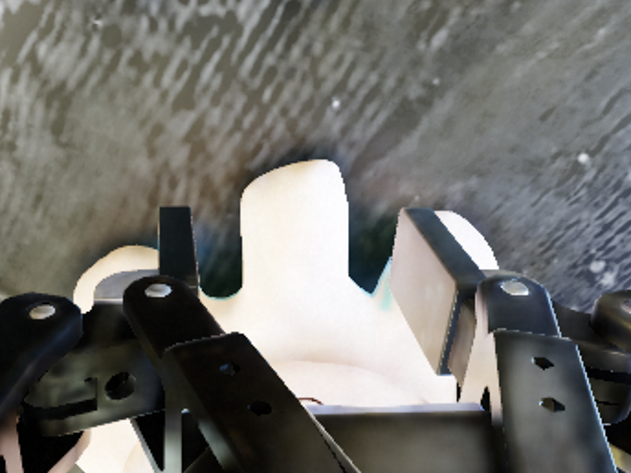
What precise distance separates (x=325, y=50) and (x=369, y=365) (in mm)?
90

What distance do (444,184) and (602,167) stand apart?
0.156 ft

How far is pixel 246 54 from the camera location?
0.638ft

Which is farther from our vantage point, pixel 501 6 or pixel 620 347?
pixel 501 6

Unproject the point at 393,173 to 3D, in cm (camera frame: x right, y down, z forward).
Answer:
(2.3, -1.8, 22.4)

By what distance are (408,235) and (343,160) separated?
60 mm

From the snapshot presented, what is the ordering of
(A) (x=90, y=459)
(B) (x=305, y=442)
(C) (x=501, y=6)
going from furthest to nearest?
(A) (x=90, y=459) > (C) (x=501, y=6) > (B) (x=305, y=442)

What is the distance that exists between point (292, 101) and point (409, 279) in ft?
0.223

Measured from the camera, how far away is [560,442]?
0.286 feet

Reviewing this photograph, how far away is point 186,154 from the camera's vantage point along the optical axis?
209 mm

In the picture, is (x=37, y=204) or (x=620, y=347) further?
(x=37, y=204)

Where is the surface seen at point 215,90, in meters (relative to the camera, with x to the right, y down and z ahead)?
(-0.027, -0.039, 0.199)

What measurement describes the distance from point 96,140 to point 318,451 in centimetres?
14.5

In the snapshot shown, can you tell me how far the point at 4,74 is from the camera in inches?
7.32

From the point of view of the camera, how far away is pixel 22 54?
184 millimetres

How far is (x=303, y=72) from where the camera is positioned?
0.200m

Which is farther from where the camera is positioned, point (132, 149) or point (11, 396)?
point (132, 149)

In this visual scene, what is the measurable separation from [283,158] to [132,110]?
4.5 centimetres

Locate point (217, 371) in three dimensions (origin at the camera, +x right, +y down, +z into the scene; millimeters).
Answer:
(-13, 17, 92)

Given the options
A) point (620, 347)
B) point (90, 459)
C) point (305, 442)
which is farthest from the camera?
point (90, 459)

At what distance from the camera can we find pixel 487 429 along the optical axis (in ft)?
0.323

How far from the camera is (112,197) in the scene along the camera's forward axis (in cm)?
21.3

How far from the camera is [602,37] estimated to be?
0.685 feet
